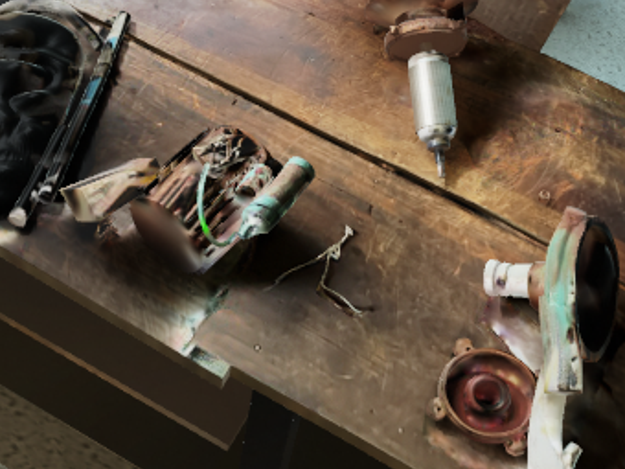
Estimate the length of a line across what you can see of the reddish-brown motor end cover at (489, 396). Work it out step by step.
Physical size ≈ 13.5 cm
Edge pixels: (470, 439), (509, 353)
Size in the image = sqrt((509 - 470)^2 + (439 - 353)^2) = 94 px
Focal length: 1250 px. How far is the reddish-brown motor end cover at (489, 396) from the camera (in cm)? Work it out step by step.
Distance = focal length * physical size / size in the image = 1250 * 13.5 / 94 = 179.5 cm
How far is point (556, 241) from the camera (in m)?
1.67
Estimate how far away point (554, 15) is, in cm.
258.3
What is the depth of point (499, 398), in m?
1.72
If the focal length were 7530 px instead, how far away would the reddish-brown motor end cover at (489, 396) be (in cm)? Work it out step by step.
Distance = focal length * physical size / size in the image = 7530 * 13.5 / 94 = 1081.4 cm
